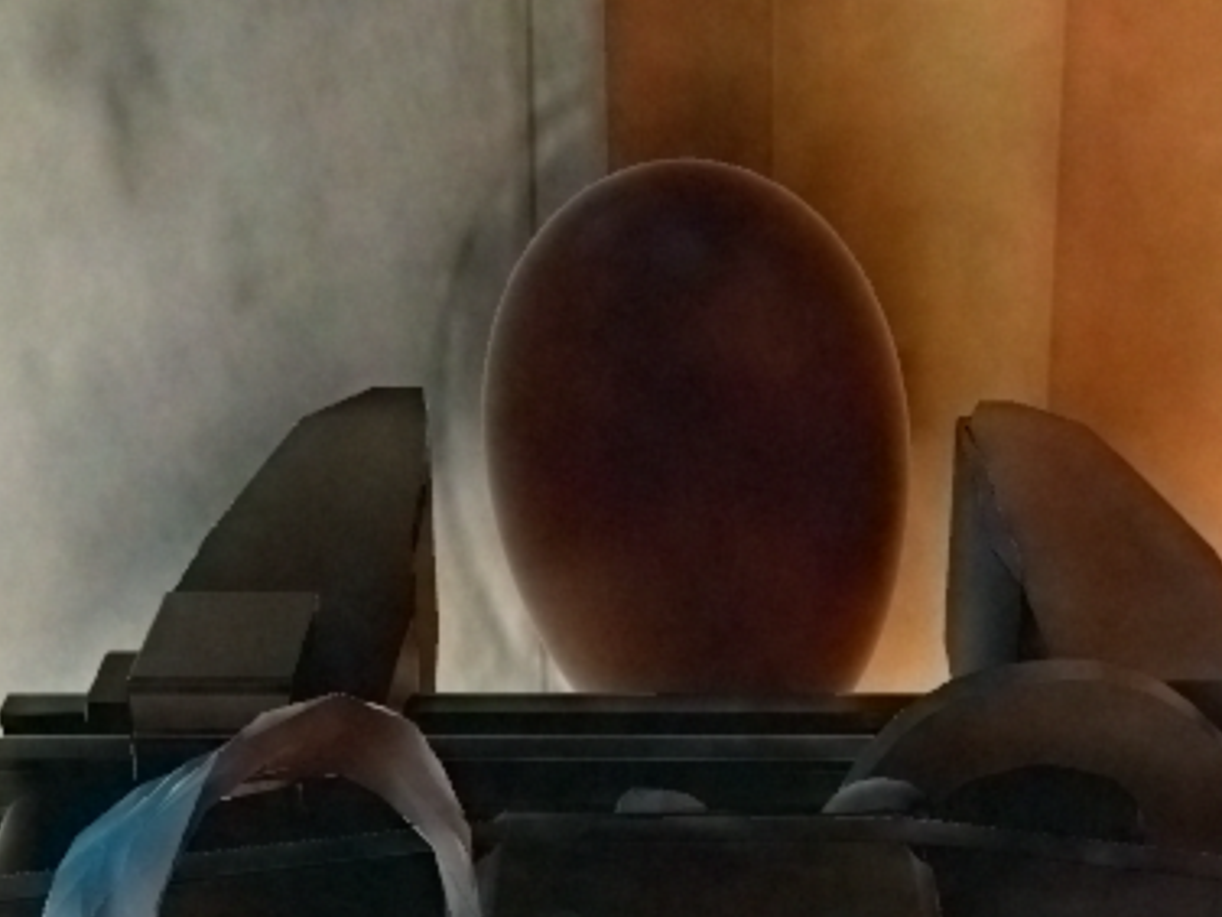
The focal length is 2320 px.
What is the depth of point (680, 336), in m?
0.194
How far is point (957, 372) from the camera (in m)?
0.221
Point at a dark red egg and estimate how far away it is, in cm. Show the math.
Position in the image: (674, 473)
Endpoints: (481, 425), (909, 425)
Span in pixels = 909 - 481 = 428 px
Real span ≈ 3.8 cm
Distance = focal length × real span / span in pixels = 2320 × 3.8 / 428 = 20.6 cm
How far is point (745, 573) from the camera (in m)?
0.199
